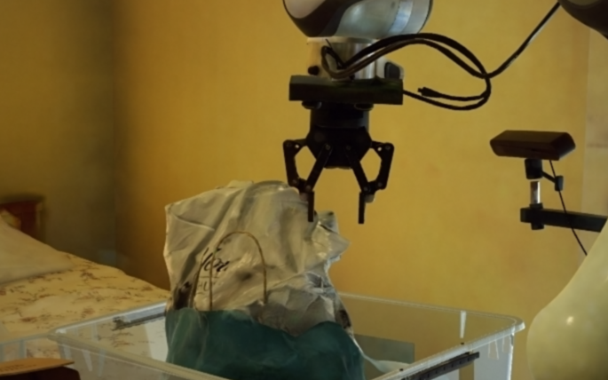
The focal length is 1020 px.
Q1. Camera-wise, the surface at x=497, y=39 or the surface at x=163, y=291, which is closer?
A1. surface at x=497, y=39

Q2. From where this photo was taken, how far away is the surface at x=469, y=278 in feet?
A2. 7

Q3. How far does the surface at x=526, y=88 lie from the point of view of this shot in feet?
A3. 6

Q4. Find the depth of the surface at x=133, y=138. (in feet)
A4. 11

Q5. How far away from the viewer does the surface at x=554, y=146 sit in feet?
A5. 5

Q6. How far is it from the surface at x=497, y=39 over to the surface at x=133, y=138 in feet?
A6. 5

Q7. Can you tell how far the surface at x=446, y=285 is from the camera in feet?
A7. 7

